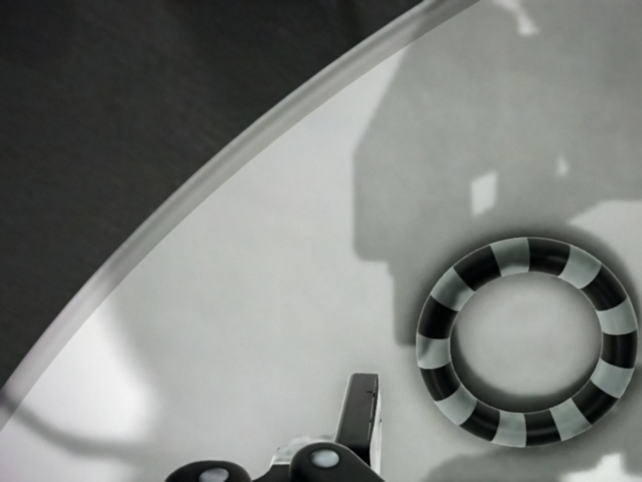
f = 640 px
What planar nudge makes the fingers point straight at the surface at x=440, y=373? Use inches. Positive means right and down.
(-0.9, -0.1)

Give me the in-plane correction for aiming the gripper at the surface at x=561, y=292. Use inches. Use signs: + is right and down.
(0.5, -0.9)

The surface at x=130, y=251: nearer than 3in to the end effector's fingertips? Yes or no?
No.

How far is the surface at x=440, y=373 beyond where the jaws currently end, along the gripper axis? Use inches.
0.3

